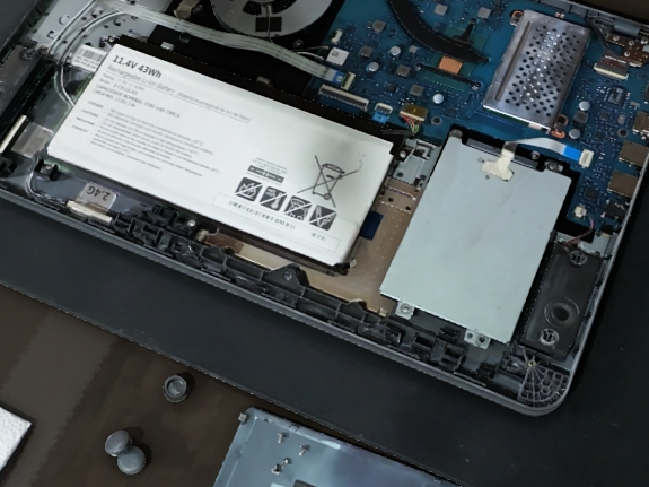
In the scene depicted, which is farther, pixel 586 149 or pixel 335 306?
pixel 586 149

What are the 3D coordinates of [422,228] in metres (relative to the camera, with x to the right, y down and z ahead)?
(0.053, -0.008, 0.509)

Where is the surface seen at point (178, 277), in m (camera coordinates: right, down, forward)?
(-0.080, 0.019, 0.522)

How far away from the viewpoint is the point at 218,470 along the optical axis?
481 mm

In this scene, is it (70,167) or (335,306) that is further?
(70,167)

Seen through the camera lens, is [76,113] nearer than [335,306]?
No

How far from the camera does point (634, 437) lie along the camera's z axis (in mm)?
475

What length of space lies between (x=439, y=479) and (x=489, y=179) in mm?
163

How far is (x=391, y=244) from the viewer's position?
0.516m

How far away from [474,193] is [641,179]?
93 millimetres

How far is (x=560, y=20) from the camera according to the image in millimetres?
565

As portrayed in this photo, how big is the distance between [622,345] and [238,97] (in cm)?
25.3

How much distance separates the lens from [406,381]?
19.37 inches

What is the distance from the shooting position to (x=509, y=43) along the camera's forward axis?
1.837 ft

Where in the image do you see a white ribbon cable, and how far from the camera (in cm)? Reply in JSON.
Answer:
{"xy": [545, 142], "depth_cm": 53.0}

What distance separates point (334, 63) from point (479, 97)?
0.287 feet

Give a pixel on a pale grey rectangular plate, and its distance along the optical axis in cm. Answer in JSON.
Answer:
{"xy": [480, 290], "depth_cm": 49.3}

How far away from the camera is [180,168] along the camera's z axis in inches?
20.95

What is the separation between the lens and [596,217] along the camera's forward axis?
1.688ft
